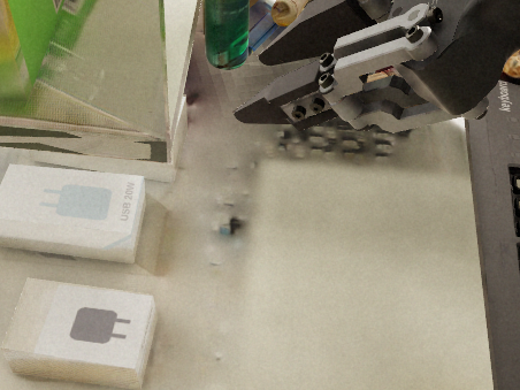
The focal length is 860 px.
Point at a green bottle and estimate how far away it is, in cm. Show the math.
Location: (222, 28)
Edges: (205, 8), (249, 8)
Span in the image = 249 - 205 = 44 px
Physical span ≈ 3.1 cm
Depth = focal length · physical span / span in the image = 860 · 3.1 / 44 = 60.6 cm
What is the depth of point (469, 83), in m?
0.280
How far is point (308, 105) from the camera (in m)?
0.337
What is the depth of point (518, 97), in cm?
60.9
